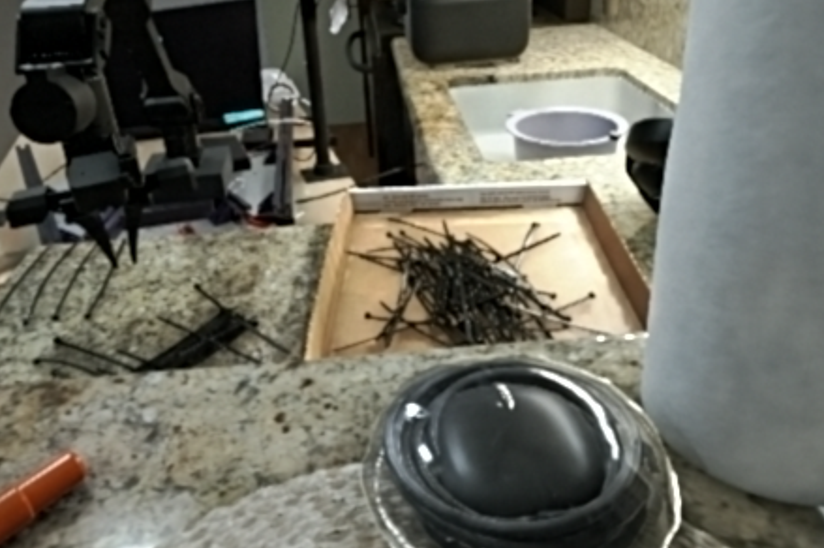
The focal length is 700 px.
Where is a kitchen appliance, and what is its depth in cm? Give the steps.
Pixel: (468, 14)
Endpoints: (405, 20), (530, 10)
Apparent span = √((530 - 405)² + (20 - 10)²) = 125 px
Real span ≈ 29.4 cm
Distance from the camera = focal length · real span / apparent span = 700 · 29.4 / 125 = 164.6 cm
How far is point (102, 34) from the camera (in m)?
0.67
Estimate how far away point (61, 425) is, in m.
0.44
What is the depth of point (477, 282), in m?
0.76
